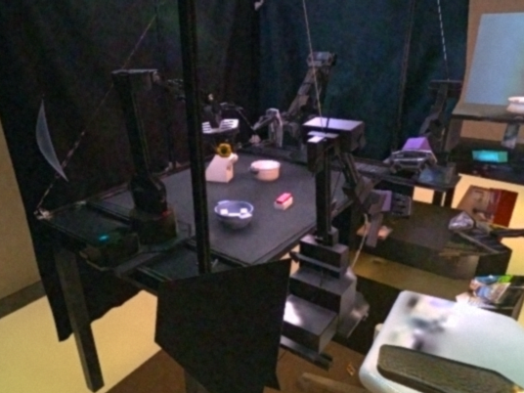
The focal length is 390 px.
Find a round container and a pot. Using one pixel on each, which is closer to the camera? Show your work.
Round container: pixel (259, 170), depth ≈ 155.8 cm
Pot: pixel (225, 223), depth ≈ 117.5 cm
Comparison: 117.5 < 155.8
Closer to the camera: pot
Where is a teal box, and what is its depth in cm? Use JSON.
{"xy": [481, 154], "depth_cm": 176.2}
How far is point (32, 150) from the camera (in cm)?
121.0
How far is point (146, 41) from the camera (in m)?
1.45
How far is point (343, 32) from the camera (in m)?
1.68
